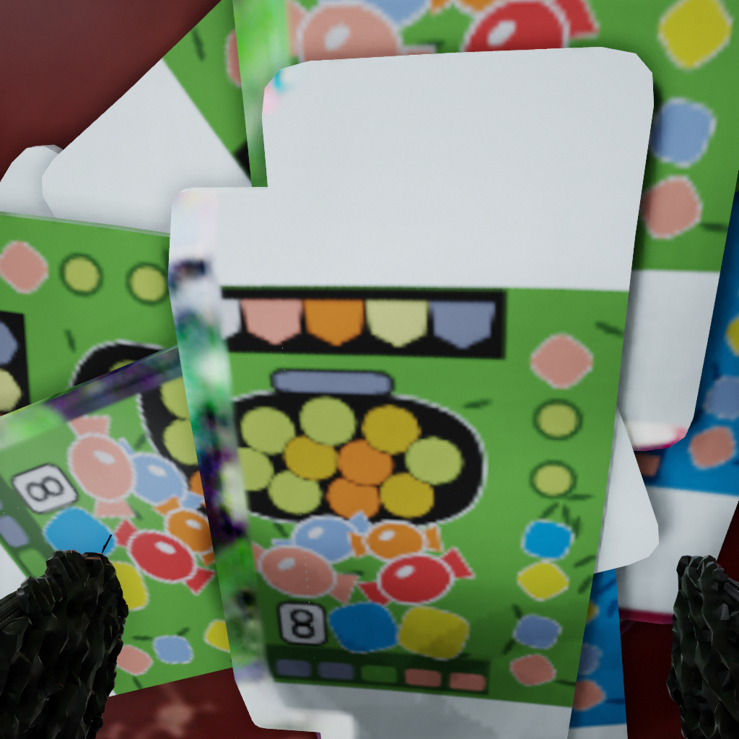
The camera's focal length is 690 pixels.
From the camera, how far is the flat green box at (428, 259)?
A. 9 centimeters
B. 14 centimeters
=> A. 9 centimeters
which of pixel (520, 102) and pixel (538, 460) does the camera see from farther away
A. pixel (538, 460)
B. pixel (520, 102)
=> A. pixel (538, 460)
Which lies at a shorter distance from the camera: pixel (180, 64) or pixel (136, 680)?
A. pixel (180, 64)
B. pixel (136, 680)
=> A. pixel (180, 64)
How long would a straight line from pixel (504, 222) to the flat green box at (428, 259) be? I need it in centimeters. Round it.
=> 1 centimeter.
